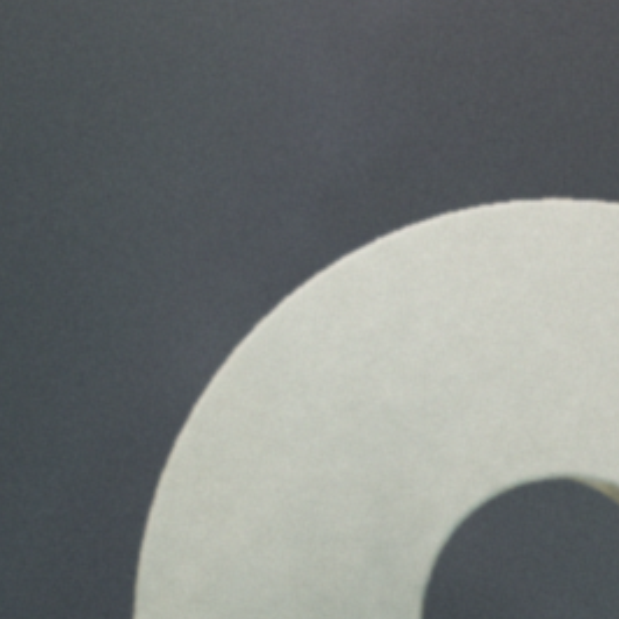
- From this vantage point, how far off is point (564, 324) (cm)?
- Around 14.2 centimetres.
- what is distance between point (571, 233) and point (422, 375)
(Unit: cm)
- 3.0 centimetres or so.
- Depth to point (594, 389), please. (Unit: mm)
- 141 millimetres, roughly.
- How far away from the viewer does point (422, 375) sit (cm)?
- Its depth is about 14.2 centimetres.
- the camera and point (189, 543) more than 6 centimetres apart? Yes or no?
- Yes
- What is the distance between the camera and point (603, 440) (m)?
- About 0.140 metres from the camera.
